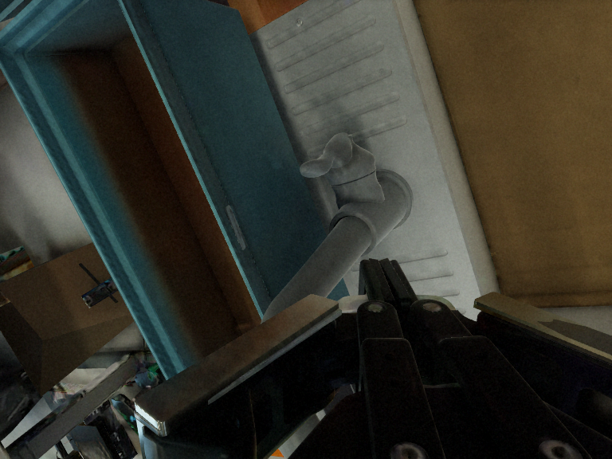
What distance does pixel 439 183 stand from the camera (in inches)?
12.66

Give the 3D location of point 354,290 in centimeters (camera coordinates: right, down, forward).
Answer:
(4.4, 5.6, 39.2)

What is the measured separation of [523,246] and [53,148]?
15.57 inches

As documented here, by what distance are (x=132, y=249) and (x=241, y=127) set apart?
0.342 ft

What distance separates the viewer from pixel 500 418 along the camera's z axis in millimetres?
79

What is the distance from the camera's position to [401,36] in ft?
0.965

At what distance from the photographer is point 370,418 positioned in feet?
0.271

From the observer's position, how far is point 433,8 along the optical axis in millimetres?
362

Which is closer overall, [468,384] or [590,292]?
[468,384]

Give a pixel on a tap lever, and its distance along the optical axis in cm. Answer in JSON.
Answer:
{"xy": [352, 160], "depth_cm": 28.3}

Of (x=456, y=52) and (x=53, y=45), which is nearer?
(x=53, y=45)

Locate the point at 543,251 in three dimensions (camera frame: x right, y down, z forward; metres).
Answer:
(0.223, 0.021, 0.400)

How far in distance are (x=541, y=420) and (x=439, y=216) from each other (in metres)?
0.264

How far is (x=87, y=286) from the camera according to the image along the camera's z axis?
146.8 cm

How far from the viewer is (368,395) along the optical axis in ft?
0.285

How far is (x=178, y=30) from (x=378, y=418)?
0.713 feet

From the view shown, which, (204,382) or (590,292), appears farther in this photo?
(590,292)

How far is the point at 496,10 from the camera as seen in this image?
34.0 centimetres
